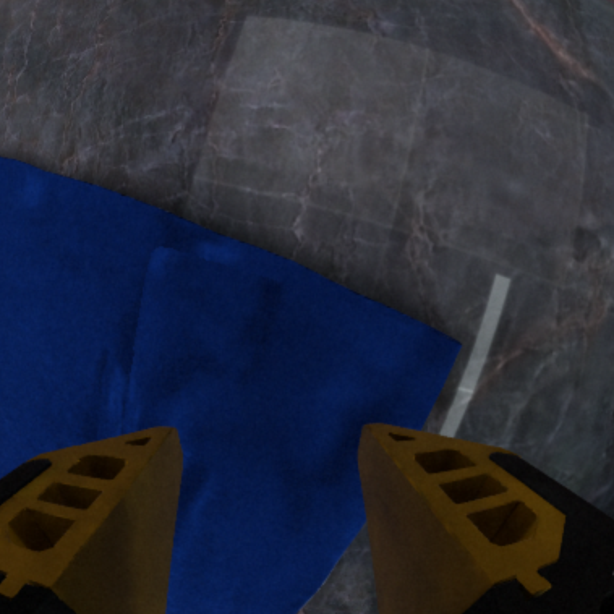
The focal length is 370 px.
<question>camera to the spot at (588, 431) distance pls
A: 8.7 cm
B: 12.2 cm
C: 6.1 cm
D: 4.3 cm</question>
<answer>B: 12.2 cm</answer>
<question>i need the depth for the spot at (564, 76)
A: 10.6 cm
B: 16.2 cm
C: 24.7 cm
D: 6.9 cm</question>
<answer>A: 10.6 cm</answer>
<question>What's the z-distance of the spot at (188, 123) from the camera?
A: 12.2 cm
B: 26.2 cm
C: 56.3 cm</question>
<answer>A: 12.2 cm</answer>
